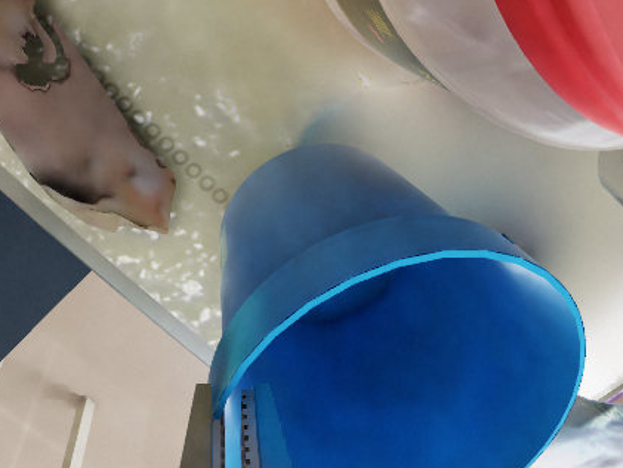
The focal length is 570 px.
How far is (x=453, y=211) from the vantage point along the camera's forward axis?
0.331 meters

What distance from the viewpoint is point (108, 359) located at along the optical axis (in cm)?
124.3

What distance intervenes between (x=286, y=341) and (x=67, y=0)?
197 mm

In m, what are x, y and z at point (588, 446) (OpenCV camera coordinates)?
(0.116, 0.085, 0.207)

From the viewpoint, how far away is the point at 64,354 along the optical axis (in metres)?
1.220

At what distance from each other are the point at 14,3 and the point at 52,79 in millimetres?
41

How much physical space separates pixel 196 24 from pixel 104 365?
3.761 feet

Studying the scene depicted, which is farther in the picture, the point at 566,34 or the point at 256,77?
the point at 256,77

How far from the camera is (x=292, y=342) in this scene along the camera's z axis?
265 millimetres

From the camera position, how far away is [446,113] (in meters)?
0.305

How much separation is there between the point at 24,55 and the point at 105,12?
0.149 ft

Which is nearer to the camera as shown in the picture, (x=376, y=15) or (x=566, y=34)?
(x=566, y=34)

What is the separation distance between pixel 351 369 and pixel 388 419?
35 mm

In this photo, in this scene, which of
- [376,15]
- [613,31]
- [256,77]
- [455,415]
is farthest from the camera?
[256,77]

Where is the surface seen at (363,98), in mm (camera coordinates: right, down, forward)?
(28, -70, 294)

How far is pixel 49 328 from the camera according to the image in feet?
3.887

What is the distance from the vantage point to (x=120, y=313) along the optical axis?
1.197 metres

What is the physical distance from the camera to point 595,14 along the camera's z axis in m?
0.090

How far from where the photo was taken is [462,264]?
0.225 m

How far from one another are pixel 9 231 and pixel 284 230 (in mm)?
782

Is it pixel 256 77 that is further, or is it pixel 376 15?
pixel 256 77

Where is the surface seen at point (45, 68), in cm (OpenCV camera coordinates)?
(-13.2, -8.4, 25.9)

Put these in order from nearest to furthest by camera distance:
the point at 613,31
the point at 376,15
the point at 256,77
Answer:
the point at 613,31 < the point at 376,15 < the point at 256,77
